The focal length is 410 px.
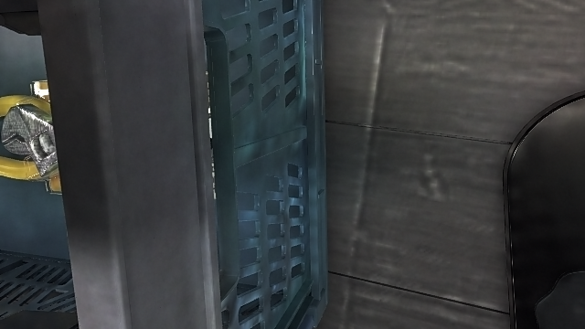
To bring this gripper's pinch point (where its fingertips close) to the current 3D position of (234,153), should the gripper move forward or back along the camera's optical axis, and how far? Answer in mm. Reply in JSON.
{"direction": "back", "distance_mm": 42}

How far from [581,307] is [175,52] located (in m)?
0.197

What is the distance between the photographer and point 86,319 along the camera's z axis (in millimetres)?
71

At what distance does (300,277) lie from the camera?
196 millimetres

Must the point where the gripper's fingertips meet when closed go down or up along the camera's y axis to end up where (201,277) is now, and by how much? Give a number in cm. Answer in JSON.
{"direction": "down", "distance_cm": 2.3}

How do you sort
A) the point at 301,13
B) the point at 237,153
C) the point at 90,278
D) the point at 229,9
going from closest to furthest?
1. the point at 90,278
2. the point at 237,153
3. the point at 301,13
4. the point at 229,9

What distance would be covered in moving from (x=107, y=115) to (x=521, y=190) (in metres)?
0.175

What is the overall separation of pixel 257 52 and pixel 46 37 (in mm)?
84

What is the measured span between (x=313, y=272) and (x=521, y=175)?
0.346 feet

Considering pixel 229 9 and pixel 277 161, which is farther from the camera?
pixel 229 9

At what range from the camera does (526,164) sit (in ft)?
0.582

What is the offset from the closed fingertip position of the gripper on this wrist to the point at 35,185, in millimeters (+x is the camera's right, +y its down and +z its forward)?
(-95, 11, 117)

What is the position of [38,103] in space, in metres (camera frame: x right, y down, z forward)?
(-0.153, -0.037, 0.246)

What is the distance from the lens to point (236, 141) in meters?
0.127

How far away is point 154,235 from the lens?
0.254 feet

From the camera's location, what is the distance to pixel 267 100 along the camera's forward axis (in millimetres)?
211

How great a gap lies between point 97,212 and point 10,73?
258 millimetres

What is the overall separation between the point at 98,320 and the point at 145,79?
4.3cm

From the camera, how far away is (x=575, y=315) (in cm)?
18.0

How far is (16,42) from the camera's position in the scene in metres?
0.258

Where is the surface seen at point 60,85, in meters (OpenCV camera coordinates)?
(-0.036, -0.012, 0.064)

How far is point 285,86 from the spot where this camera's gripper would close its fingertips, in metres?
0.085

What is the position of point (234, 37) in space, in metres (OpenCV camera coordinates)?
(-0.030, -0.065, 0.211)

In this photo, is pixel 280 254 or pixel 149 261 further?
pixel 280 254

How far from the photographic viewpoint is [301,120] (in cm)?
19.2

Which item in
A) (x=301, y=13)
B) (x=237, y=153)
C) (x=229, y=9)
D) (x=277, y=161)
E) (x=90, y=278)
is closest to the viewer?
(x=90, y=278)
